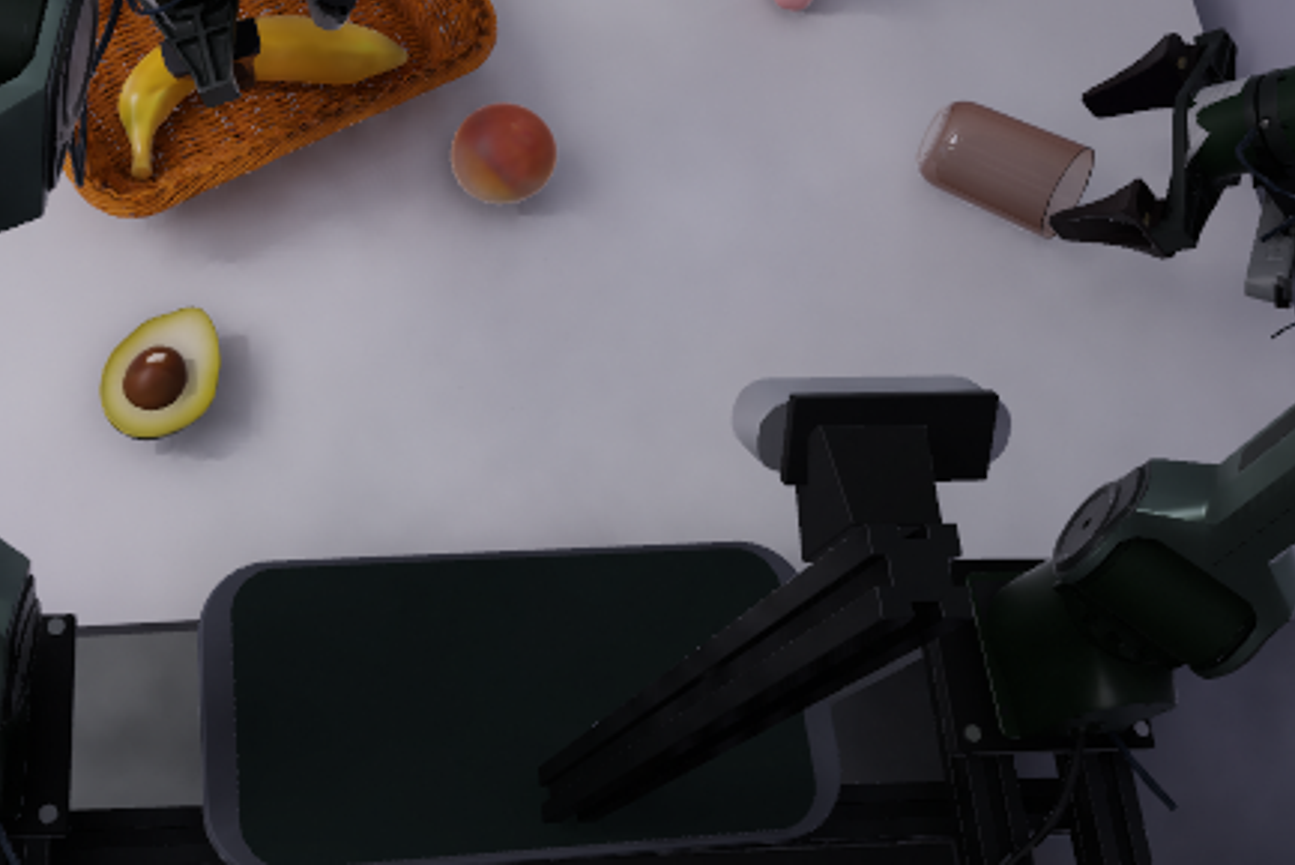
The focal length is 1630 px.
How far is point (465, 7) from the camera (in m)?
1.05
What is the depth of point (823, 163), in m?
1.12
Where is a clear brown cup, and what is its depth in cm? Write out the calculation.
Location: (964, 139)
Edges: (924, 132), (1079, 198)
Span in pixels = √((1079 − 924)² + (198 − 132)²) = 168 px
Physical span ≈ 11.3 cm
Distance from the camera = focal length × physical span ÷ span in pixels = 1630 × 11.3 ÷ 168 = 109.6 cm
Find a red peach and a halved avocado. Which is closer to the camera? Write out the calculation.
Red peach: pixel (488, 160), depth ≈ 101.8 cm
Halved avocado: pixel (136, 378), depth ≈ 91.9 cm
Depths: 91.9 < 101.8
Closer to the camera: halved avocado
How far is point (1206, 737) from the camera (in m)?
1.36
